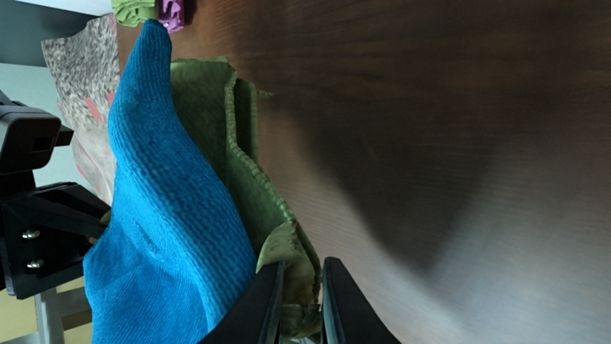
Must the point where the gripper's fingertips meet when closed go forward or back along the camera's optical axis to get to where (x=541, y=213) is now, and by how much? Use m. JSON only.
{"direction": "forward", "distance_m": 0.087}

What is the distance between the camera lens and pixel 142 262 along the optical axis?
6.58 inches

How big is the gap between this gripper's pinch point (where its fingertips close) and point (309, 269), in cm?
0.7

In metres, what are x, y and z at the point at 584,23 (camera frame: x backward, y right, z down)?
(-0.158, 0.132, -0.070)

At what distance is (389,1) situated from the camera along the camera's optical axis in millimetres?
237

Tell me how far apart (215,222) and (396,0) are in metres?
0.208

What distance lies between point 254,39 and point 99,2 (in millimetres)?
941

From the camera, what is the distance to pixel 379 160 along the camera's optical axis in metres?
0.255

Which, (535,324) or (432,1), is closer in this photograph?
(535,324)

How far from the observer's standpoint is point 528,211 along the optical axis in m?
0.182

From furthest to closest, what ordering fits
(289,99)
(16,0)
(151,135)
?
(16,0), (289,99), (151,135)

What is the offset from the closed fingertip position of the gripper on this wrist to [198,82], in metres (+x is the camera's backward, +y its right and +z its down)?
(-0.080, -0.054, -0.073)

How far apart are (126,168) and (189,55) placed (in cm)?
44.8

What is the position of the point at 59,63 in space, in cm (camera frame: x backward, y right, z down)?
(-134.0, -98.8, -43.6)

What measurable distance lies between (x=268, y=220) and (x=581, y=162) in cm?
15.8

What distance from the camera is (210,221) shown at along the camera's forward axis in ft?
0.339

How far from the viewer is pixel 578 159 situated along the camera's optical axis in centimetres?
16.4

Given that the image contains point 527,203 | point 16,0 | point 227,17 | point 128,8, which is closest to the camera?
point 527,203

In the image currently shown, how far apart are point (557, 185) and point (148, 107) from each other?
0.195 meters

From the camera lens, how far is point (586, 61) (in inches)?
6.24

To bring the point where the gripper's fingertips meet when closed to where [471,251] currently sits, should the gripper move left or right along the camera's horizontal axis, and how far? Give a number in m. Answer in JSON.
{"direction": "right", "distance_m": 0.104}

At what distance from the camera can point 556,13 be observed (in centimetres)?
16.6

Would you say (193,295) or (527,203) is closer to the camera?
(193,295)

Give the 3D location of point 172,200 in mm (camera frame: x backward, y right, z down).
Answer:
(-105, -42, 9)

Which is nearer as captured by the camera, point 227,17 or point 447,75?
point 447,75

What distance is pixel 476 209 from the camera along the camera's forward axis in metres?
0.203

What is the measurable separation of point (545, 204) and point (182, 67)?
205 mm
